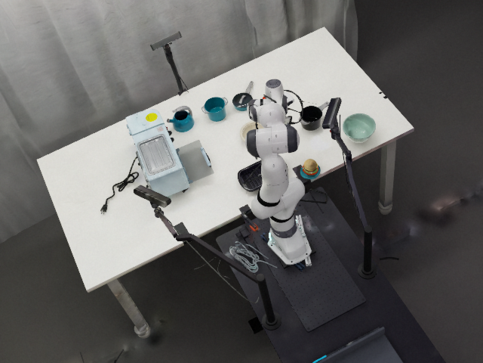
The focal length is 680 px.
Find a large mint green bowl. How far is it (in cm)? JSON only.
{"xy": [357, 129], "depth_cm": 353.0}
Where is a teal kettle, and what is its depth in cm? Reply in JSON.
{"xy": [187, 121], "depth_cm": 366.6}
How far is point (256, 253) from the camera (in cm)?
322.3
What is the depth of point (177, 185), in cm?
339.7
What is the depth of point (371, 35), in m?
4.988
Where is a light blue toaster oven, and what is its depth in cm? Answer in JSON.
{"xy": [177, 180], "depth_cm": 336.4}
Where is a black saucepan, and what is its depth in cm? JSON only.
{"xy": [312, 116], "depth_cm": 362.6}
